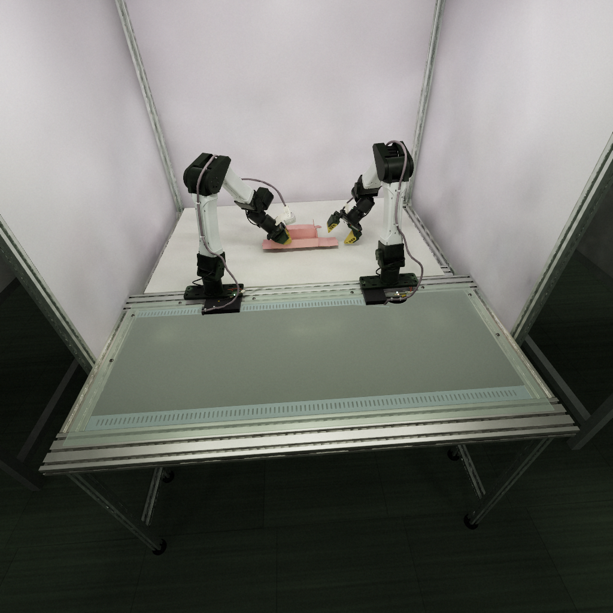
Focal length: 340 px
[INFO] the pink cardboard box near column 310, row 239 depth value: 1.37 m
[INFO] the surface at column 254, row 175 to the pink cardboard box near column 310, row 239 straight line: 0.59 m
[INFO] the surface at column 310, row 5 depth (from camera): 1.31 m
[INFO] est. distance the surface at column 427, row 501 to the surface at column 2, row 515: 1.75 m
[INFO] line length the surface at column 310, row 5 to the surface at column 348, row 216: 0.82 m
